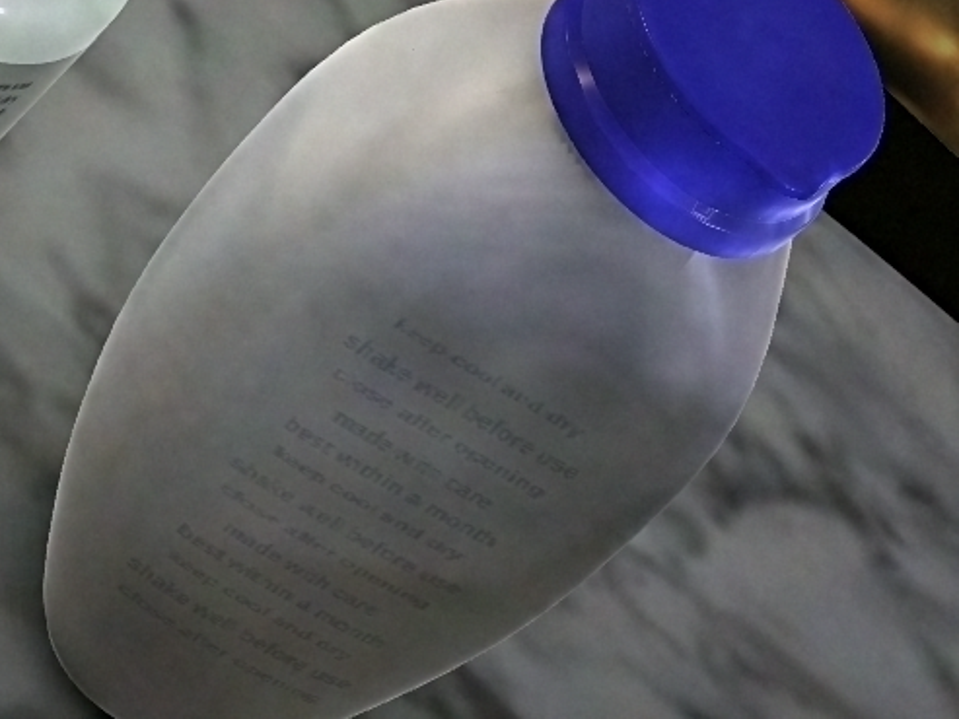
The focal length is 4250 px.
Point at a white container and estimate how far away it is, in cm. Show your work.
Position in the image: (395, 366)
Opposite edges: (195, 198), (559, 602)
Apparent size = sqrt((559 - 195)**2 + (602 - 198)**2) = 544 px
Physical size ~ 6.8 cm
Depth = focal length * physical size / apparent size = 4250 * 6.8 / 544 = 53.1 cm
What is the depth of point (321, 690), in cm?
54.6
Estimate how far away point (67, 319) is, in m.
0.599
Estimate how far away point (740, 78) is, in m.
0.483
